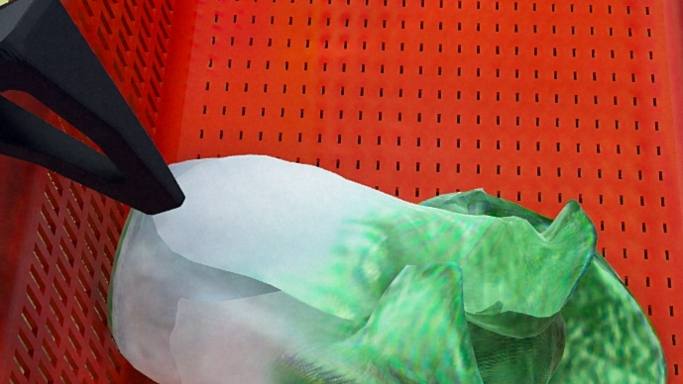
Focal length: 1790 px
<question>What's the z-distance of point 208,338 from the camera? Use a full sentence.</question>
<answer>In camera coordinates, point 208,338 has a depth of 54.8 centimetres.</answer>
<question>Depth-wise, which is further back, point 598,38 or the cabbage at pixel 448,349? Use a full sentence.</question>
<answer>Of point 598,38 and the cabbage at pixel 448,349, the one farther from the camera is point 598,38.</answer>
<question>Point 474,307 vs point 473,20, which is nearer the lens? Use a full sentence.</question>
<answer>Of point 473,20 and point 474,307, the one nearer the lens is point 474,307.</answer>
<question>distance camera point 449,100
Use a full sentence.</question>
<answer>Point 449,100 has a depth from the camera of 67.3 centimetres.</answer>
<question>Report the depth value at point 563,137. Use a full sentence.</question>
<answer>Point 563,137 has a depth from the camera of 66.2 centimetres.</answer>
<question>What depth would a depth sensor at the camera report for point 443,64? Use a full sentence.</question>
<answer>Point 443,64 has a depth from the camera of 68.4 centimetres.</answer>
